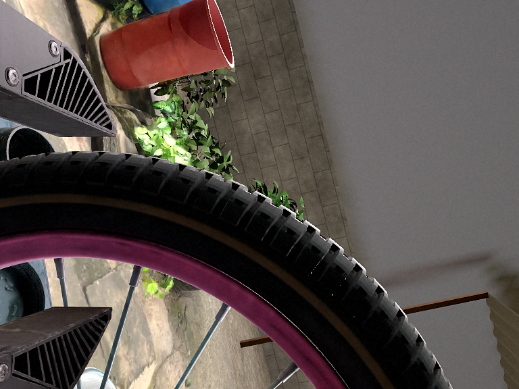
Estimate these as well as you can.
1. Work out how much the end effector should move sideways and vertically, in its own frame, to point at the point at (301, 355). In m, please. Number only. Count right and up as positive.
(0.091, -0.060)
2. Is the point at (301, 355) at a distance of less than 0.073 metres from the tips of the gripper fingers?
No
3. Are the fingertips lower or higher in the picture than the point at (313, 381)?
Higher
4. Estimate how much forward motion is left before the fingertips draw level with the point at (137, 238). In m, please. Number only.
0.009
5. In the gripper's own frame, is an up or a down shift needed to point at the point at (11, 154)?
up
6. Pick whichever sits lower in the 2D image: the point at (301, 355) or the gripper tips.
The point at (301, 355)
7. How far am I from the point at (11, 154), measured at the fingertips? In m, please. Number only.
0.342
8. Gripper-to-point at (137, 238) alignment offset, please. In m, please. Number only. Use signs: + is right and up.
(0.015, -0.008)
